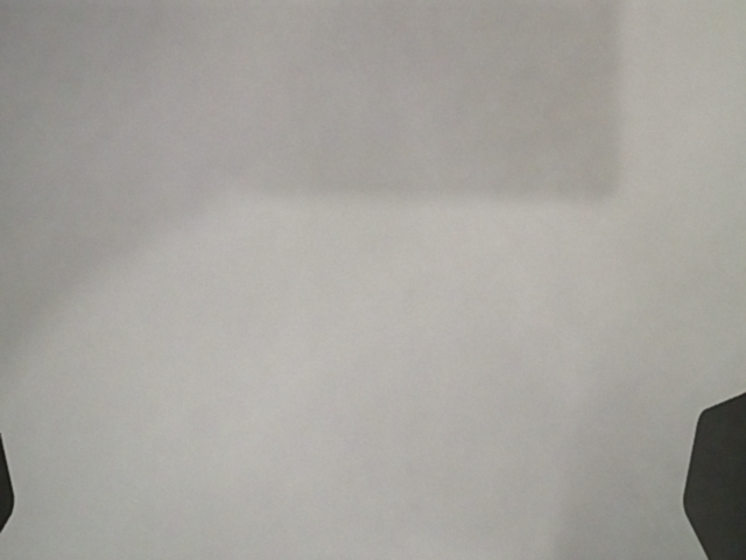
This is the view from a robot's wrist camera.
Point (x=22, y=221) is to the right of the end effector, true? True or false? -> False
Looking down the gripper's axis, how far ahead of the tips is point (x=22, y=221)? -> About 12.2 centimetres
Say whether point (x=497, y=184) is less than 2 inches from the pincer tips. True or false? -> False
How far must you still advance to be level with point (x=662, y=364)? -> About 10.0 centimetres
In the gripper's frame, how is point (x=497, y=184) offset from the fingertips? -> Right: 3.2 centimetres, down: 1.1 centimetres, forward: 12.1 centimetres
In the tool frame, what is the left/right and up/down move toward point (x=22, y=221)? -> Left: 8.2 centimetres, down: 2.1 centimetres
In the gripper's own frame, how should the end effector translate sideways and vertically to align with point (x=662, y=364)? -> Right: 6.9 centimetres, down: 4.8 centimetres
